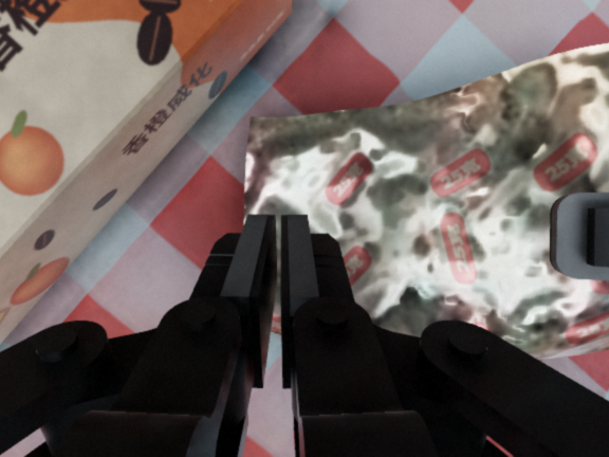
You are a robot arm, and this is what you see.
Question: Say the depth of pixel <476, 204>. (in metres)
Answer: 0.129m

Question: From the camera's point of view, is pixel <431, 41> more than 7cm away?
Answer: yes

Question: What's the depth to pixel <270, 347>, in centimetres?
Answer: 16.9cm

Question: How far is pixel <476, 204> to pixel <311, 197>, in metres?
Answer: 0.056m

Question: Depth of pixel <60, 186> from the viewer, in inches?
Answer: 4.4in

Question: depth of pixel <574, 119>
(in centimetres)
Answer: 12.5cm

